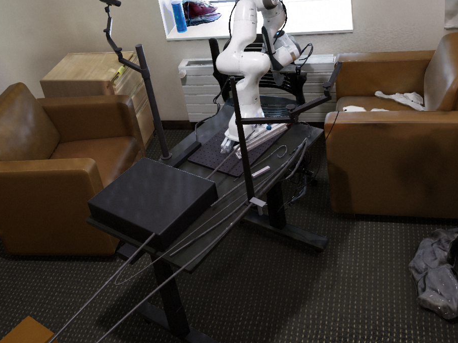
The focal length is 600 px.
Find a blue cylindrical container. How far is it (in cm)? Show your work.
Location: (181, 20)
Opposite edges: (176, 0), (182, 32)
Span in the image = sqrt((182 - 176)^2 + (32 - 0)^2) = 33 px
Real span: about 22.6 cm
Distance from the camera = focal length * real span / span in the image = 600 * 22.6 / 33 = 410.9 cm
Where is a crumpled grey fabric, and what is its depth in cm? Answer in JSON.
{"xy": [435, 268], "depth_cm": 286.7}
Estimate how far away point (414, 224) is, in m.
3.239
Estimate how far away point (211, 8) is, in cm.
418.1
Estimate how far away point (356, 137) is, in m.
3.019
